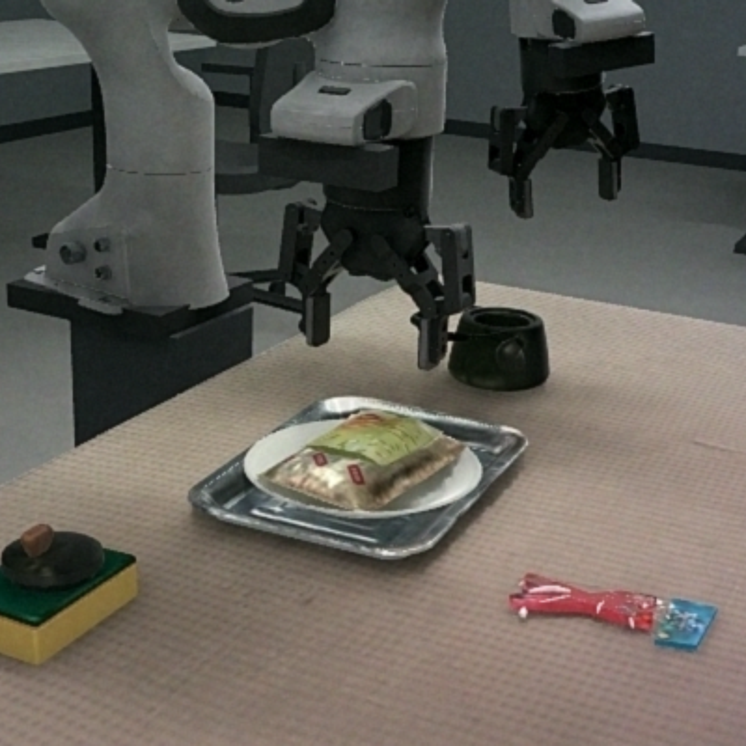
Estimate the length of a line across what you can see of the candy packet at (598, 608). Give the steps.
Real size ≈ 12.8 cm
Opposite edges: (509, 592), (706, 629)
Size in the image = √((706 - 509)² + (629 - 592)²) = 200 px
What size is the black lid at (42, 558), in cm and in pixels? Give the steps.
Real size ≈ 6.1 cm
Opposite edges: (3, 549), (96, 572)
Size in the image = √((96 - 3)² + (572 - 549)²) = 96 px
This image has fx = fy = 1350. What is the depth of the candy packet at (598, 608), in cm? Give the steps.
Depth = focal length · real size / size in the image = 1350 · 12.8 / 200 = 86.4 cm
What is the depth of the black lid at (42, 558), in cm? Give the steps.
Depth = focal length · real size / size in the image = 1350 · 6.1 / 96 = 85.8 cm
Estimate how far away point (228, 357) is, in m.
1.476
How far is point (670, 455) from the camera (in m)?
1.143
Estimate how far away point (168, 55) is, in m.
1.330
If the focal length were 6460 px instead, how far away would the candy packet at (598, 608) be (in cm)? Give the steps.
Depth = focal length · real size / size in the image = 6460 · 12.8 / 200 = 413.4 cm
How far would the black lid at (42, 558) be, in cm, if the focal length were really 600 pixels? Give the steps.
Depth = focal length · real size / size in the image = 600 · 6.1 / 96 = 38.1 cm
